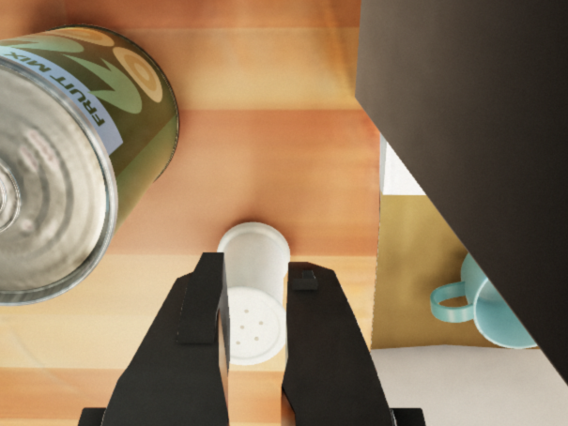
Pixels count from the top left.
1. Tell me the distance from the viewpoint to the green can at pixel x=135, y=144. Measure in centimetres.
14.6 cm
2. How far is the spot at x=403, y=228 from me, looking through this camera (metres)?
0.320 m
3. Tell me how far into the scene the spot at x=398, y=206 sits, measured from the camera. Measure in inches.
12.4 in
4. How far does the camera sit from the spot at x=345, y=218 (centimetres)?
21.1 cm
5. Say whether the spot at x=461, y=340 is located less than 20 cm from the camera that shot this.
nope
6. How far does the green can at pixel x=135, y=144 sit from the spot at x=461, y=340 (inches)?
11.1 in
